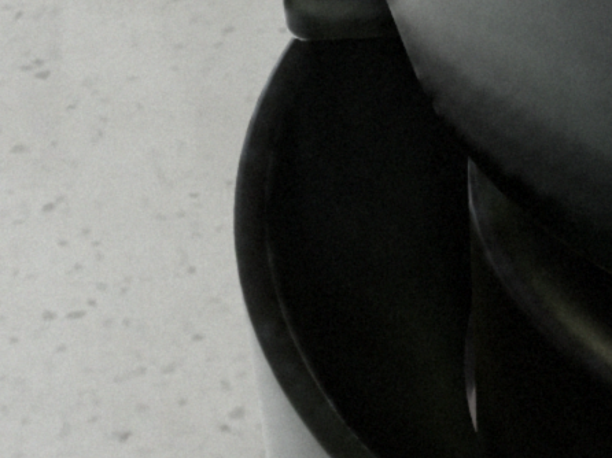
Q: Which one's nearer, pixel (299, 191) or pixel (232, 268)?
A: Pixel (299, 191).
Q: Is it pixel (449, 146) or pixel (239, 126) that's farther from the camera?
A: Pixel (239, 126).
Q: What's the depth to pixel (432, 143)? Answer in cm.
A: 36 centimetres.
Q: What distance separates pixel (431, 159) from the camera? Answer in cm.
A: 36 centimetres.
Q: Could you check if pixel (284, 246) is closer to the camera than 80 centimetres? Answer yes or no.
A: Yes.
